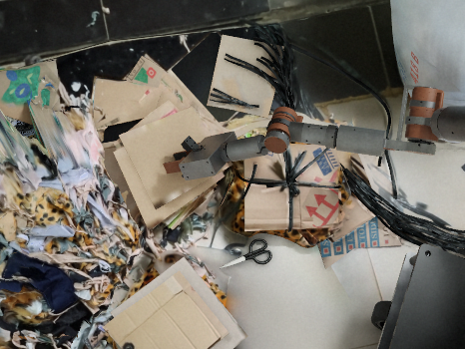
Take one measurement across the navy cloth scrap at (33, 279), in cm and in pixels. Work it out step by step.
True size ≈ 17.4 cm
Endpoints: (6, 269), (77, 296)
Apparent size = √((77 − 6)² + (296 − 269)²) = 76 px
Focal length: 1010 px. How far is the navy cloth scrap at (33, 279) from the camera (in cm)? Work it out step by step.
Depth = focal length × true size / apparent size = 1010 × 17.4 / 76 = 231.2 cm
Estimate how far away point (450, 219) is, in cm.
252.4
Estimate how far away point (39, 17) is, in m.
2.586
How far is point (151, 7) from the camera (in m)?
2.618
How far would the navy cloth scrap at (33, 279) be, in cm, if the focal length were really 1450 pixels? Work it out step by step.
Depth = focal length × true size / apparent size = 1450 × 17.4 / 76 = 332.0 cm
